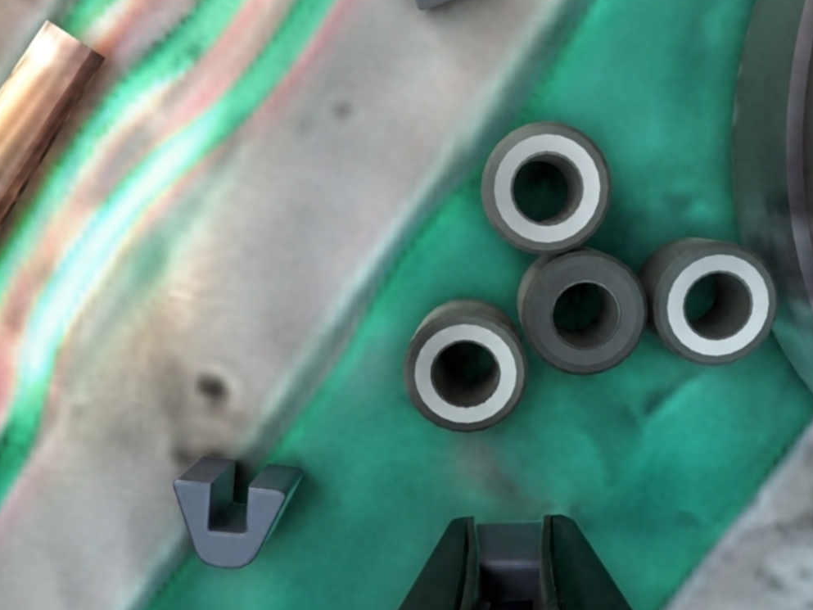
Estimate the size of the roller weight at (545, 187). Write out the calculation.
Real size ≈ 1.9 cm
Opposite edges: (507, 242), (584, 134)
Size in the image = √((584 - 507)² + (242 - 134)²) = 133 px
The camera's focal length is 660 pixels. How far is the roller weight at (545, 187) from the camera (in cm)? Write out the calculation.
Depth = focal length · real size / size in the image = 660 · 1.9 / 133 = 9.4 cm
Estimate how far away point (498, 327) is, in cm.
9.8
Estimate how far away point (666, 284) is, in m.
0.098
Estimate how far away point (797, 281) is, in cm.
9.5
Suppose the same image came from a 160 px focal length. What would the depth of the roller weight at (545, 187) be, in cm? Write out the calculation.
Depth = focal length · real size / size in the image = 160 · 1.9 / 133 = 2.3 cm
